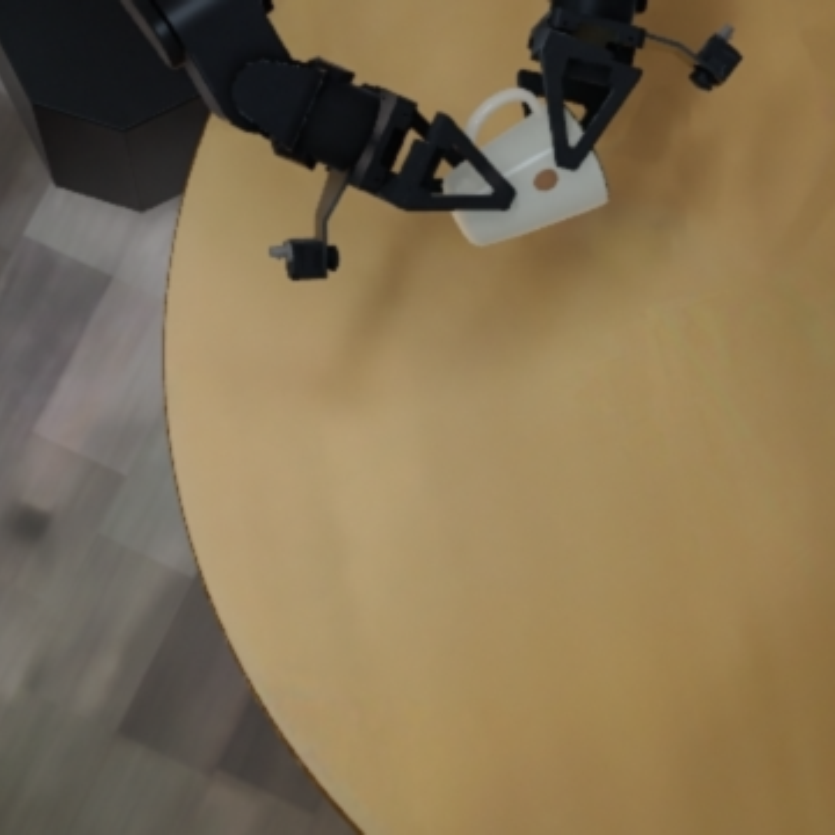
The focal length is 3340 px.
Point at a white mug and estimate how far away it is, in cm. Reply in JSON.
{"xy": [543, 205], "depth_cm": 222.0}
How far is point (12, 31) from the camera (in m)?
2.984
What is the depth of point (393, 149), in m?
2.271
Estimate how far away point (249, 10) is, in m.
2.154
